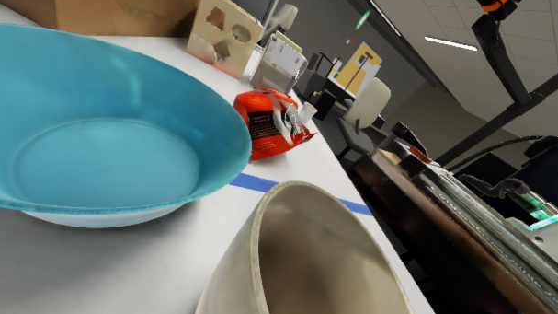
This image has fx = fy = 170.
Tell me which of the blue bowl at (119,132) and the spot at (284,23) is more distant from the lens.

Between the spot at (284,23) and the blue bowl at (119,132), the one that lies farther from the camera is the spot at (284,23).

Give me the range from the camera to the office chair at (347,133).

The depth at the office chair at (347,133) is 1.696 m.

The spot at (37,71) is how far from the camera?

Judging by eye, the spot at (37,71) is 0.122 m from the camera.

Say the depth of the wooden shape sorter cube at (215,37).

The wooden shape sorter cube at (215,37) has a depth from the camera of 0.404 m.

Could you estimate how far the spot at (43,68) is from the camera?

The spot at (43,68) has a depth from the camera of 0.125 m.

